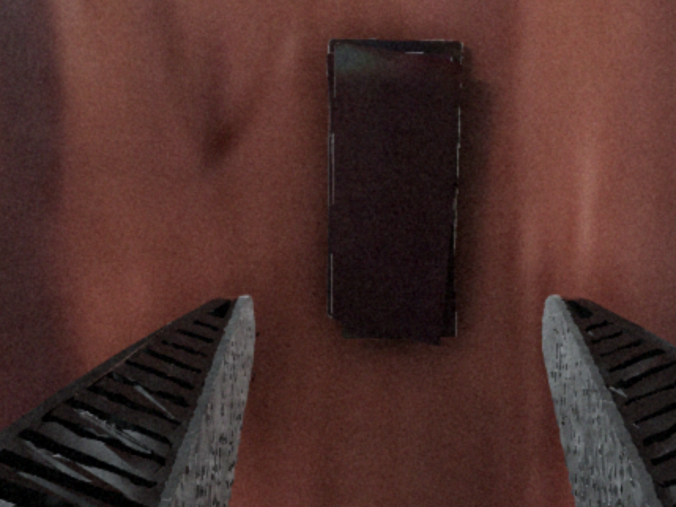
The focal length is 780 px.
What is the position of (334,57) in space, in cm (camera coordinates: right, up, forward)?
(-0.1, 3.6, 14.5)

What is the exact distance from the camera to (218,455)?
10.4 centimetres

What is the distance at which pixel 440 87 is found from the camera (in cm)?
14.3

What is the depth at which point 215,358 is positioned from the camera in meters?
0.10

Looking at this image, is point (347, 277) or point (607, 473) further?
point (347, 277)

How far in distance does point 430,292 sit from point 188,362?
0.06m

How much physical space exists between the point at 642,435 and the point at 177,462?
54mm

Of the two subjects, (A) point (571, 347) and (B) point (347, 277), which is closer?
(A) point (571, 347)

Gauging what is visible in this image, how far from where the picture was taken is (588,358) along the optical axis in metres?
0.10

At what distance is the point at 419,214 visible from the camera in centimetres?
14.9

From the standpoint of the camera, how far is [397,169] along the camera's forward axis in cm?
14.7

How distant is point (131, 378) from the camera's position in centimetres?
10.2

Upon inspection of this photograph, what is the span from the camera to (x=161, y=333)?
11.2 centimetres

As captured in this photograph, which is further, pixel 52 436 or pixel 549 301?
pixel 549 301

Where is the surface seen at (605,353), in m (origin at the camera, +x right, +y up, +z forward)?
(0.036, -0.014, 0.104)

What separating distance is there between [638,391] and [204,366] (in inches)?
2.21

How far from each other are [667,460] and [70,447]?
2.73 inches
